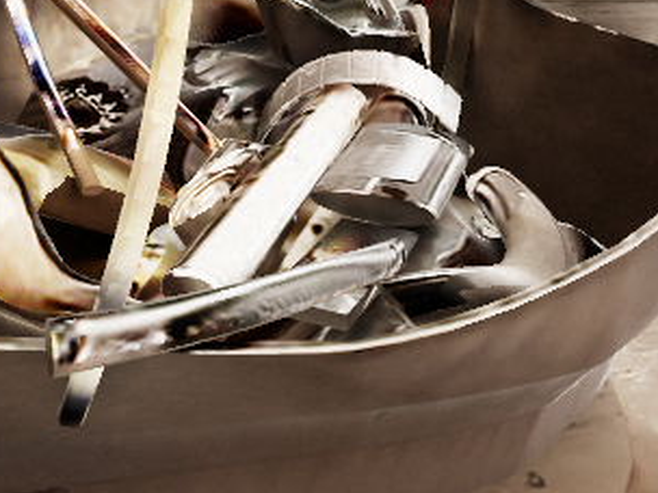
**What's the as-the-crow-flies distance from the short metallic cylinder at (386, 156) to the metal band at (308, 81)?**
Approx. 70 mm

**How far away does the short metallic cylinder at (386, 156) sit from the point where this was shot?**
Approx. 314 mm

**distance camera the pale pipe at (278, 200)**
Approx. 281 mm

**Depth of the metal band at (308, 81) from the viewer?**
Approx. 360 mm

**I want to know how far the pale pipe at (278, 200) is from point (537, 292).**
Approx. 111 mm

